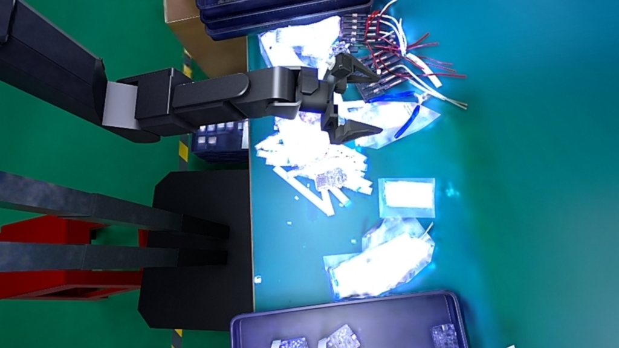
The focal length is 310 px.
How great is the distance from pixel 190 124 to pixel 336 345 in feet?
1.570

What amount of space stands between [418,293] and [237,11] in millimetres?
683

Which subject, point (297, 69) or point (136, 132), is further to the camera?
point (136, 132)

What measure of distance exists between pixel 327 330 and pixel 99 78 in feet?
1.867

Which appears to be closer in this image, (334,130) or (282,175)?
(334,130)

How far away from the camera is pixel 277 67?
49.7cm

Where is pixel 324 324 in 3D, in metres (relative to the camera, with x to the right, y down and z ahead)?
(0.028, 0.268, 0.552)

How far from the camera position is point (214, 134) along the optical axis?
1415 millimetres

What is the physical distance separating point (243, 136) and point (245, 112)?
0.850 m

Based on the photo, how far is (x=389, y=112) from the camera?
0.637 meters

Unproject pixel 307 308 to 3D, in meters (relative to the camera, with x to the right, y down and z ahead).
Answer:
(-0.003, 0.234, 0.537)

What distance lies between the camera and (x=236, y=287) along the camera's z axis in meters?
1.145

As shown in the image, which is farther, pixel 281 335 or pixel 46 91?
pixel 281 335

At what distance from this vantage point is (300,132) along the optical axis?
0.640m

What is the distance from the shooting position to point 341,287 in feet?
1.837

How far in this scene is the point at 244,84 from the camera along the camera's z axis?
493 millimetres

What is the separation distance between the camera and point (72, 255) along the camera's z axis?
532 mm
